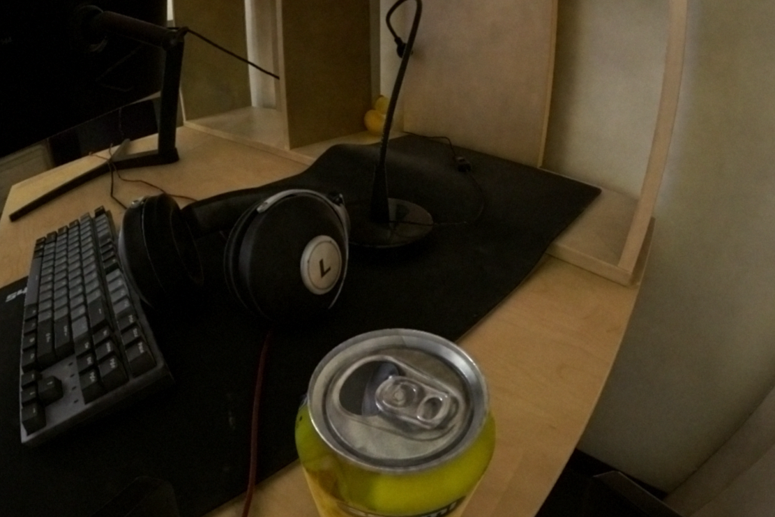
To grab the spot at pixel (x=623, y=280), do I steer left or right? Return JSON.
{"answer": "right"}
To grab the red cable at (x=264, y=354), do I steer left or right? Return JSON.
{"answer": "left"}
To grab the black headphones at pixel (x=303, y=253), do I steer left or right? Return JSON.
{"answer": "left"}
To grab the spot at pixel (x=183, y=301), do I steer left or right? Return JSON.
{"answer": "left"}
